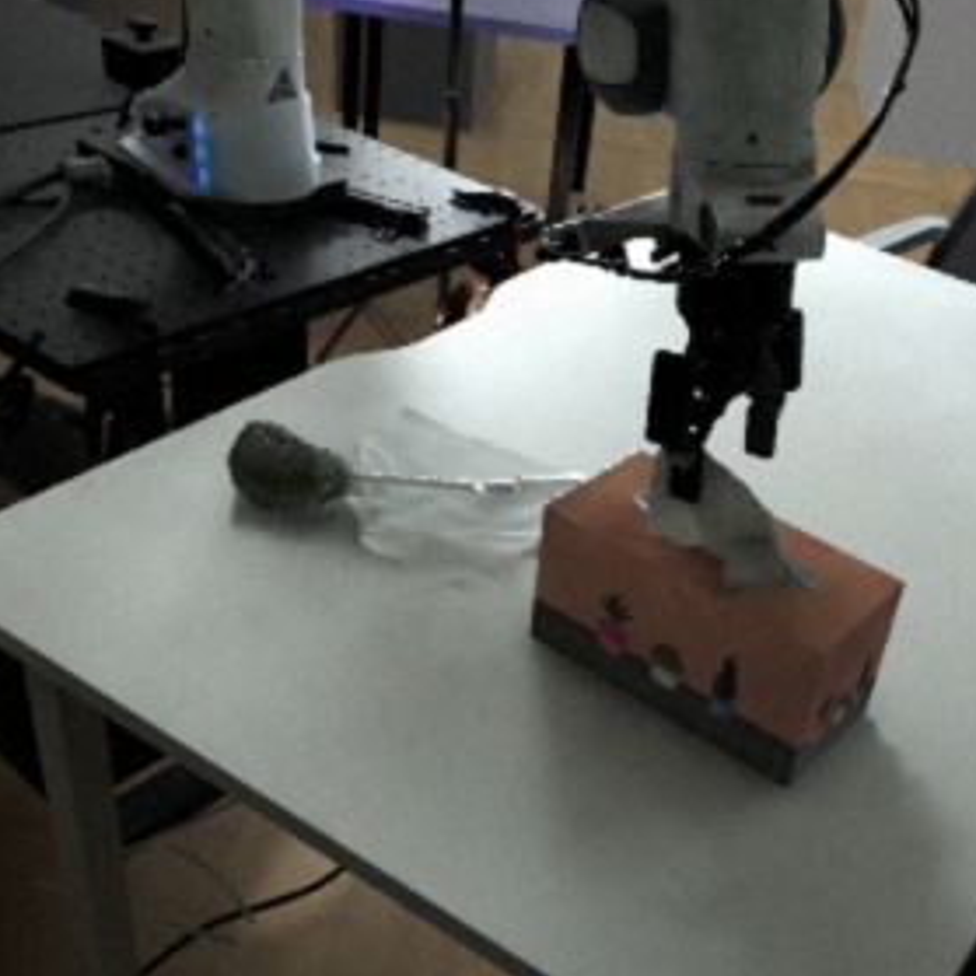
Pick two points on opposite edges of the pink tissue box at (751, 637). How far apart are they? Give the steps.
Physical size ~ 26.7 cm
Endpoints: (542, 533), (870, 697)
Apparent size = sqrt((870 - 542)**2 + (697 - 533)**2) = 367 px
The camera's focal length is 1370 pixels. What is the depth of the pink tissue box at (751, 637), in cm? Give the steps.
Depth = focal length * physical size / apparent size = 1370 * 26.7 / 367 = 99.7 cm
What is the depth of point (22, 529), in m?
1.067
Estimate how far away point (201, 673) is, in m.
0.966
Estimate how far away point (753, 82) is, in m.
0.767
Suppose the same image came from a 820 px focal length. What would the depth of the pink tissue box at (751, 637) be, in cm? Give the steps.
Depth = focal length * physical size / apparent size = 820 * 26.7 / 367 = 59.7 cm
